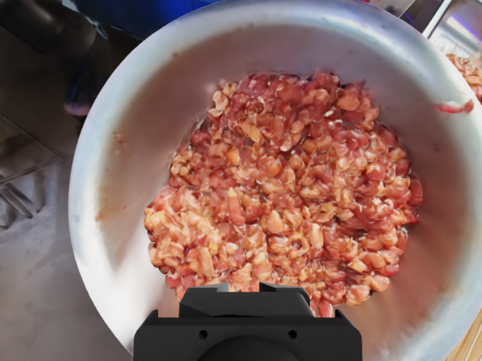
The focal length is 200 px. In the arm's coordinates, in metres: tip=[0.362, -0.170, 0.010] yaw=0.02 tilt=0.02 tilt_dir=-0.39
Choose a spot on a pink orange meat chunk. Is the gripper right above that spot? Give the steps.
Pink orange meat chunk: pixel (263, 264)
Going straight down, the gripper lands at: (241, 257)
Gap right in the image ≈ 0.030 m
Gap up in the image ≈ -0.008 m
Image right, in the arm's axes = (cos(yaw), sin(yaw)) = (cos(0.02), sin(0.02)) = (1.000, 0.020)
Image up, in the arm's axes = (-sin(yaw), cos(yaw)) = (-0.020, 1.000)
Move = gap right · image right + gap up · image up = 0.030 · (1.000, 0.020) + (-0.008) · (-0.020, 1.000) = (0.030, -0.007) m
New position = tip + move = (0.362, -0.170) + (0.030, -0.007) = (0.392, -0.177) m
Length of the move = √(0.030² + (-0.007)²) = 0.031 m
Lined up (within 0.02 m)? 0.031 ≥ 0.02, so no
